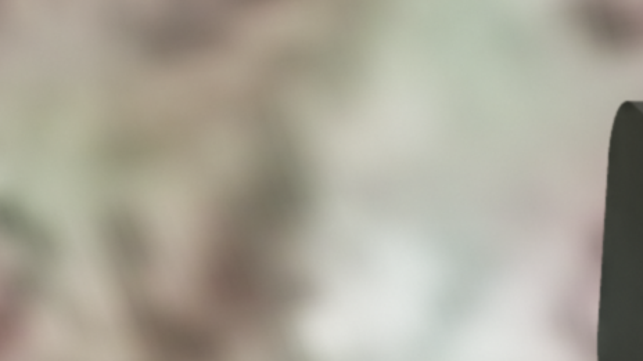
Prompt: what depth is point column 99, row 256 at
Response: 15.0 cm

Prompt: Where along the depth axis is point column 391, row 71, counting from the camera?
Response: 14.5 cm

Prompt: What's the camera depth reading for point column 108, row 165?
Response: 14.7 cm

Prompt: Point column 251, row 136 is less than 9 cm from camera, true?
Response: No

